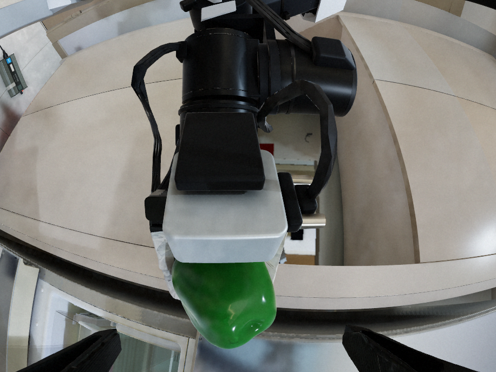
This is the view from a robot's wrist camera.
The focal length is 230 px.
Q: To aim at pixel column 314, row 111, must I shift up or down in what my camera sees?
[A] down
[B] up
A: [B]
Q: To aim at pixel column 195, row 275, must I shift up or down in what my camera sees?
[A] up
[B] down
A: [A]
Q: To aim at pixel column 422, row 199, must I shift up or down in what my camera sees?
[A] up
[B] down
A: [A]
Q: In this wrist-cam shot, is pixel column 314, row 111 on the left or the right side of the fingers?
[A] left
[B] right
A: [B]
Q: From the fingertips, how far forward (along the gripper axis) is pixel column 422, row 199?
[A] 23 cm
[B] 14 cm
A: [A]
